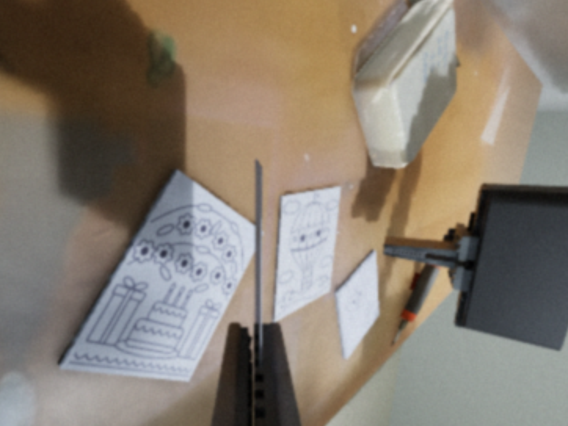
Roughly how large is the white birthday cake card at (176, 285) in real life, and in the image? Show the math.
Real span ~ 12.2 cm
Edges: (123, 375), (225, 203)
Apparent span = sqrt((225 - 123)**2 + (375 - 203)**2) = 200 px
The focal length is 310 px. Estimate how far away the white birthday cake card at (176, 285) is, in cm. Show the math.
Depth = focal length * real span / apparent span = 310 * 12.2 / 200 = 18.9 cm
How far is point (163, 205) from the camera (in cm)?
18.2
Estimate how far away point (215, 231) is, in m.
0.213
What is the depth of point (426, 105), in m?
0.333
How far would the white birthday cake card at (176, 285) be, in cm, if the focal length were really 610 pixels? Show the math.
Depth = focal length * real span / apparent span = 610 * 12.2 / 200 = 37.2 cm
